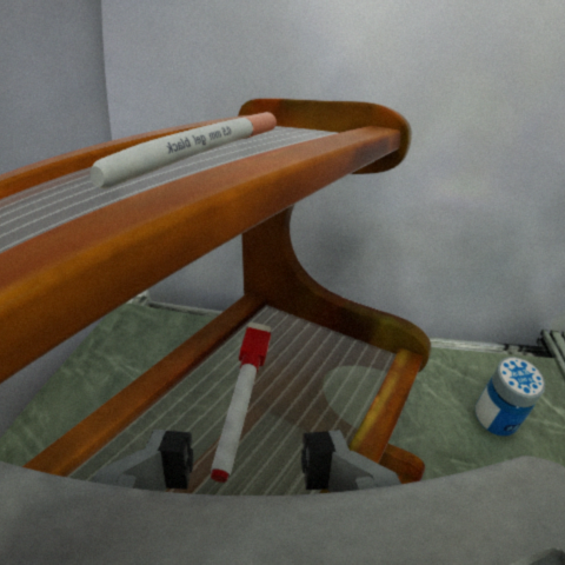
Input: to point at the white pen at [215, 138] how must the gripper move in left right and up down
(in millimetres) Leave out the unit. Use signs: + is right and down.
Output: -12, -120
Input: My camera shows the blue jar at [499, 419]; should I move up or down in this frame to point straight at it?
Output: down
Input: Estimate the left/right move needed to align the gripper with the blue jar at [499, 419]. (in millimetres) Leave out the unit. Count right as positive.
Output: +271
